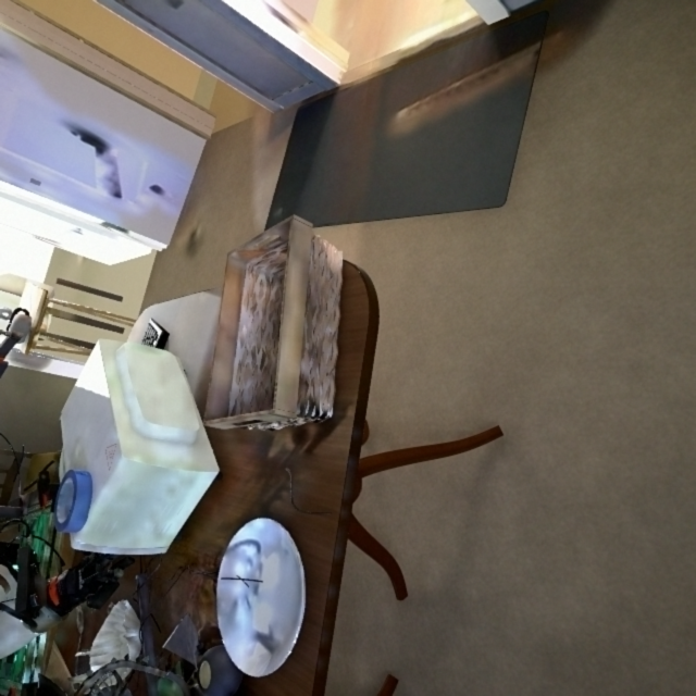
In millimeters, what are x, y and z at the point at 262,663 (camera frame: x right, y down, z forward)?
(-124, 460, 830)

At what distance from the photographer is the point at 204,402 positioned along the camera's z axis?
1197 mm

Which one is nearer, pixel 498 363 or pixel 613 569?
pixel 613 569

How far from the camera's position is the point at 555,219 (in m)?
1.57

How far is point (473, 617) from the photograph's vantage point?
146.1 centimetres

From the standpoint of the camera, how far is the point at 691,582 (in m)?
1.14

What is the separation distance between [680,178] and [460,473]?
3.019 ft

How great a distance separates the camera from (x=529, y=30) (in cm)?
180.4

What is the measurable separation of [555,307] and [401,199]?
0.78 meters

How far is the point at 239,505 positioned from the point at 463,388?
2.795 ft

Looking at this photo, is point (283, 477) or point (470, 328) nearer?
point (283, 477)

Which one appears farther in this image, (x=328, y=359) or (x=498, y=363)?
(x=498, y=363)

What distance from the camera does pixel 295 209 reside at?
101.47 inches

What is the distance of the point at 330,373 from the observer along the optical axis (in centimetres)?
89.0

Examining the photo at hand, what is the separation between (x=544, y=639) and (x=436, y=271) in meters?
1.08

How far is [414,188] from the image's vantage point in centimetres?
201.8

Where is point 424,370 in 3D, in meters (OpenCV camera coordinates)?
(0.240, 0.070, 1.786)
